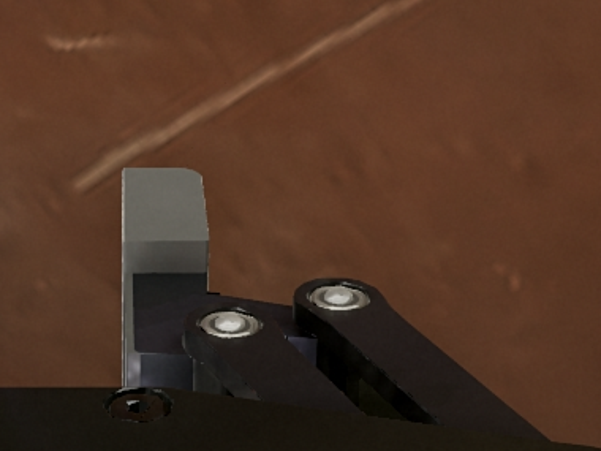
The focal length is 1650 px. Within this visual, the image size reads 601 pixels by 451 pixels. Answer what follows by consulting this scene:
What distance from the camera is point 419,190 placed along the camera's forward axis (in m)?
0.209

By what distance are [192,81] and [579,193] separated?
51mm

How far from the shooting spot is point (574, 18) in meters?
0.202

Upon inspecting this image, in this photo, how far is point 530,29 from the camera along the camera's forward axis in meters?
0.202

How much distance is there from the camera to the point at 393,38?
0.201 m

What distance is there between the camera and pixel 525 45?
0.203 m

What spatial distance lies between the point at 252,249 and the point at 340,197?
1.3cm

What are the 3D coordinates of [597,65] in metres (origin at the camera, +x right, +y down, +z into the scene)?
(0.036, -0.019, 0.205)

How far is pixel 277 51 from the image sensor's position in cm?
20.0

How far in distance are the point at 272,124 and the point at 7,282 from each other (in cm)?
3.9

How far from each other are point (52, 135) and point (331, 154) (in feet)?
0.113

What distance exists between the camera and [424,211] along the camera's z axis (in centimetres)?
21.0

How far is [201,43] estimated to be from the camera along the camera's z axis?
198mm

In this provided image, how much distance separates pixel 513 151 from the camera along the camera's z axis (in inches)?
8.19

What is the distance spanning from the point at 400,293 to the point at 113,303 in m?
0.037

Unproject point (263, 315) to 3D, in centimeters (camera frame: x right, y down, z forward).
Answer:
(-0.3, 0.7, 13.4)

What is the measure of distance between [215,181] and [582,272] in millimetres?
49

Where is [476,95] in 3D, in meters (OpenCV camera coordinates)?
(0.021, -0.016, 0.205)
